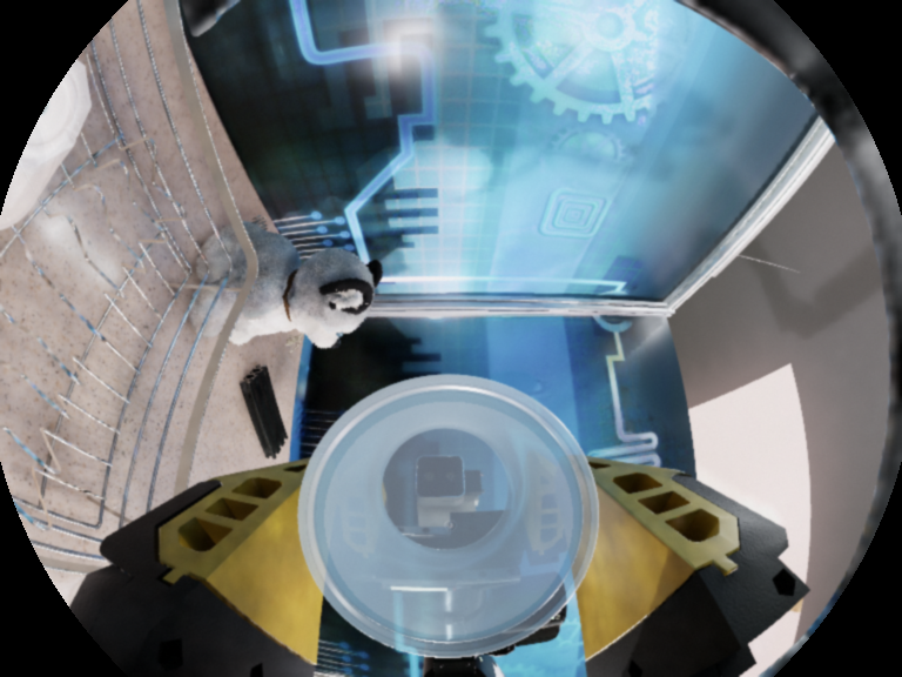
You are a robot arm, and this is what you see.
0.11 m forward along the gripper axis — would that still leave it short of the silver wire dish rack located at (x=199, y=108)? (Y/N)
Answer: Y
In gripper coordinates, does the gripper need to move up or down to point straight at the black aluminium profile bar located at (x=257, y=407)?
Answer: down
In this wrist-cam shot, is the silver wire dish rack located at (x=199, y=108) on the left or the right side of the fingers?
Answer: left
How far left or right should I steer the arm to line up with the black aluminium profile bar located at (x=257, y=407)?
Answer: 0.281 m to the left
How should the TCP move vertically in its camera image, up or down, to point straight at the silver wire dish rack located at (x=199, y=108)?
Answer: up
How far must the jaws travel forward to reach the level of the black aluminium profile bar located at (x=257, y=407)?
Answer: 0.290 m
